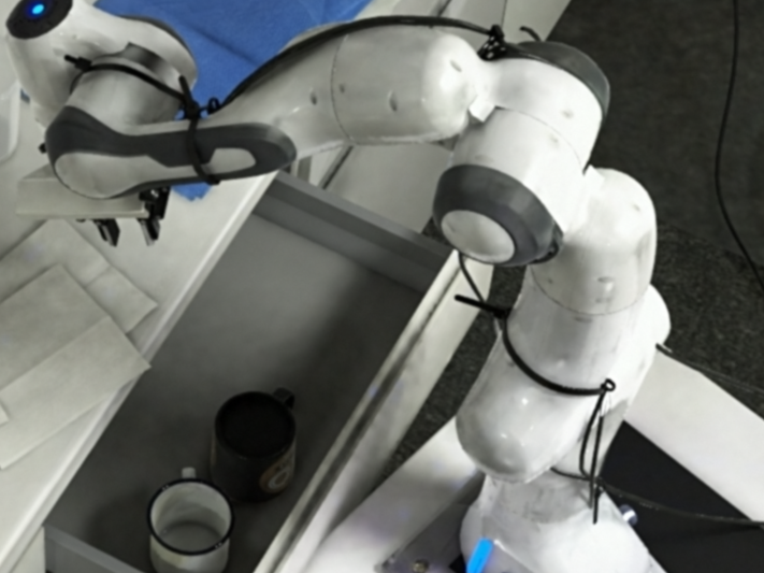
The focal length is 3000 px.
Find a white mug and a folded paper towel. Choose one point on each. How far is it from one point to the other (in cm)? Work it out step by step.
White mug: at (192, 547), depth ≈ 320.2 cm
Folded paper towel: at (56, 337), depth ≈ 312.3 cm
Offset in the image plane ≈ 27.2 cm
Depth offset = 320.2 - 312.3 = 7.9 cm
Distance = √(offset in the image plane² + depth offset²) = √(27.2² + 7.9²) = 28.3 cm
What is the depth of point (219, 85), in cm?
332.7
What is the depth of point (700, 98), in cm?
445.8
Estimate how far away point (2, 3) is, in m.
3.408
